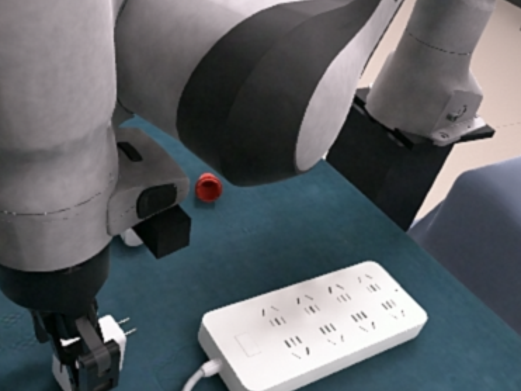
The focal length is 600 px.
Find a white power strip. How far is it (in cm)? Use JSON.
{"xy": [329, 322], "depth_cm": 57.7}
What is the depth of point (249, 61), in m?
0.27
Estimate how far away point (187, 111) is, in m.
0.29
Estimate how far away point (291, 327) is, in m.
0.56
